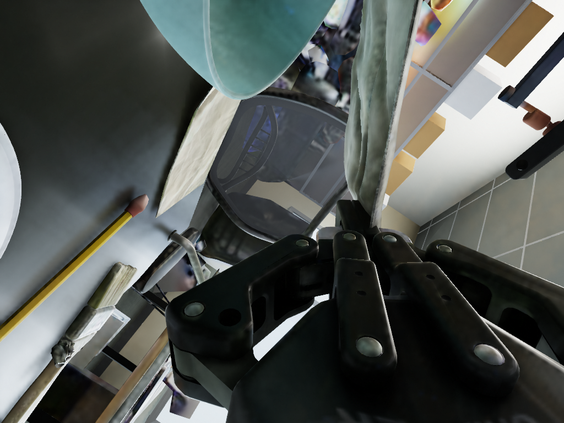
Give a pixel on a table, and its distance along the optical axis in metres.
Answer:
(148, 373), 0.424 metres

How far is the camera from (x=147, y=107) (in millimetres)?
218

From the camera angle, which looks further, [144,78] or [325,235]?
[144,78]

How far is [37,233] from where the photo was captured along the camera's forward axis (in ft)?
0.64

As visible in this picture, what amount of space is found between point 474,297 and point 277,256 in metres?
0.07

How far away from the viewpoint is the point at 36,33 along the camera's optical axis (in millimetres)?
124

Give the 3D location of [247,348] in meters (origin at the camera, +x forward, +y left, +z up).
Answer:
(0.082, 0.009, -0.034)

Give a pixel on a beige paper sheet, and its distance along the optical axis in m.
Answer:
(221,116), 0.344 m

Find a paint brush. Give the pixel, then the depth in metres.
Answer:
[88, 317], 0.317 metres

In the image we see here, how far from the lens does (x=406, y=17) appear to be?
9.8 centimetres

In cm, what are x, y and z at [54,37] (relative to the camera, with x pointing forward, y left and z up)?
(13.2, 9.2, 7.0)

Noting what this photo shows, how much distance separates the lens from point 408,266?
98 millimetres

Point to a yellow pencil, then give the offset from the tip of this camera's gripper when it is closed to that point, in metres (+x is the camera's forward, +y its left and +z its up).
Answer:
(114,227), offset (0.093, 0.169, -0.010)

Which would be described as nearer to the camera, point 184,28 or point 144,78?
point 184,28

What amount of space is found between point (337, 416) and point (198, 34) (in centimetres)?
10.8

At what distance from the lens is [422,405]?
0.07 metres

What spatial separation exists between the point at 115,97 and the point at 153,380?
1.21 metres

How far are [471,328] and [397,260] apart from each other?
35 millimetres

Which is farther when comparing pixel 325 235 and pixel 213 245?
pixel 213 245

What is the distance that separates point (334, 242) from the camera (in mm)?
120

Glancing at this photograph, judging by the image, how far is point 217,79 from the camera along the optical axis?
0.12 meters
